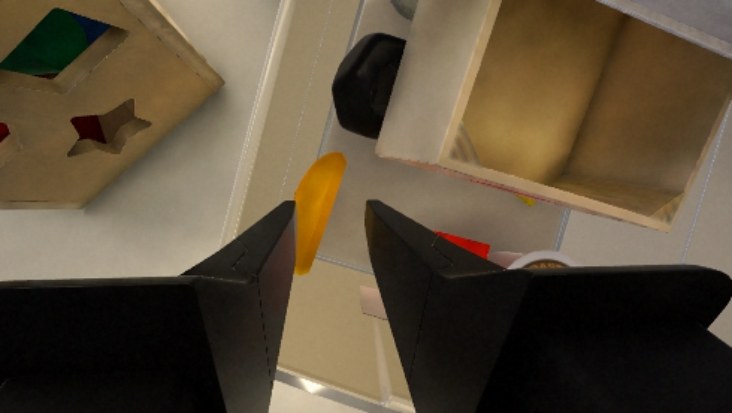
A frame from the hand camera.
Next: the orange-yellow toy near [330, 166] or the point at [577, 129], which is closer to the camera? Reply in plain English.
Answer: The orange-yellow toy near [330, 166] is nearer the lens.
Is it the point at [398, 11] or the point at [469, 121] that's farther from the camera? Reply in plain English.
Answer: Looks like the point at [398, 11].
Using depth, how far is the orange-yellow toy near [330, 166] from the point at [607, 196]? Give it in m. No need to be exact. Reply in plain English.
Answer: Just about 0.15 m.
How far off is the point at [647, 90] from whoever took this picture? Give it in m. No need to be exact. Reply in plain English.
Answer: It's about 0.18 m away.
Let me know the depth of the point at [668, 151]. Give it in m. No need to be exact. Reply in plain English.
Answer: The depth is 0.17 m.
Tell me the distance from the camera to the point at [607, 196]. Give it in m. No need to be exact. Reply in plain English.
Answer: It's 0.18 m away.
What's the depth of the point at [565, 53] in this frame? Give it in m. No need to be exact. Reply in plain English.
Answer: About 0.19 m from the camera.
